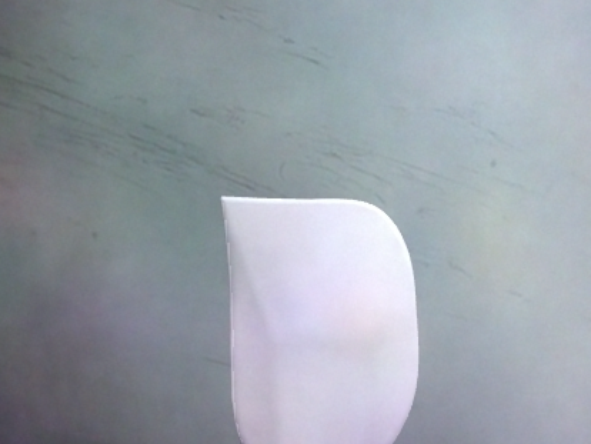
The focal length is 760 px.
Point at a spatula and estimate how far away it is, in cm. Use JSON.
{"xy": [329, 290], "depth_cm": 15.6}
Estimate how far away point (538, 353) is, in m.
0.824
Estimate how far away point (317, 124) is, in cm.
71.5
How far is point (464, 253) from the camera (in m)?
0.775
